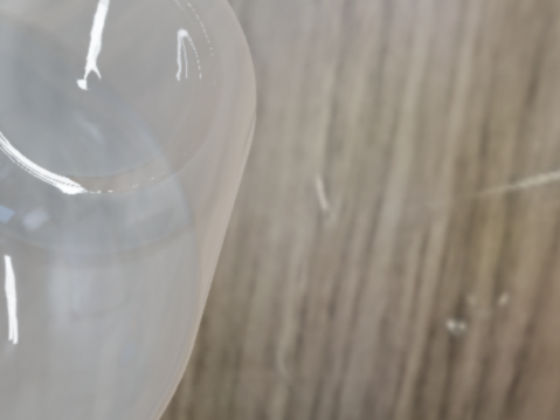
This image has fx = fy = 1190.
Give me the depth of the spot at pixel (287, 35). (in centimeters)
21.1
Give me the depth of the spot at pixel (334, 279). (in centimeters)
22.6
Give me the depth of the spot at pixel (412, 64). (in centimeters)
21.1
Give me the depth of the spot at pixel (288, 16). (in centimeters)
21.0
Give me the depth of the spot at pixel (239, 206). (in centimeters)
22.3
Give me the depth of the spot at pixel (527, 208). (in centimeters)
21.8
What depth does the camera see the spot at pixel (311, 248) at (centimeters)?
22.5
